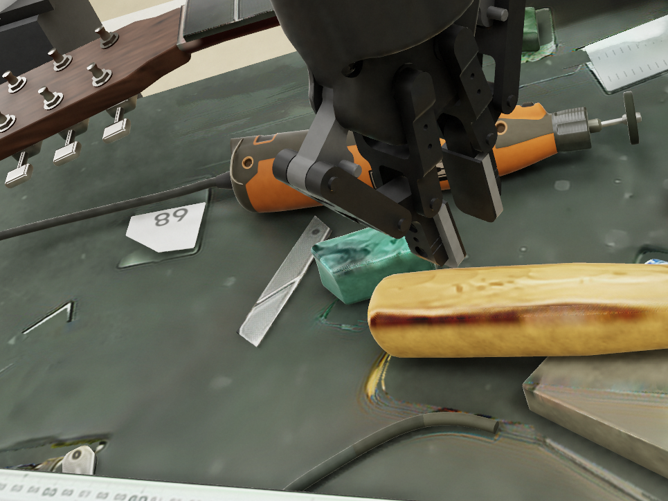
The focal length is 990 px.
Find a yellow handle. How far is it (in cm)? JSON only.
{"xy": [608, 303], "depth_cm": 42.0}
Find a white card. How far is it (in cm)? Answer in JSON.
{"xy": [181, 226], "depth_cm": 61.8}
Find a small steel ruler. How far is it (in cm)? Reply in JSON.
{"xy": [645, 48], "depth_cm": 62.7}
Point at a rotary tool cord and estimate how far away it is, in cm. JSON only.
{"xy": [16, 232], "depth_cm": 61.8}
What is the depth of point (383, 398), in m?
0.490
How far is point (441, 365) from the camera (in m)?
0.495
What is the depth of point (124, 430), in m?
0.518
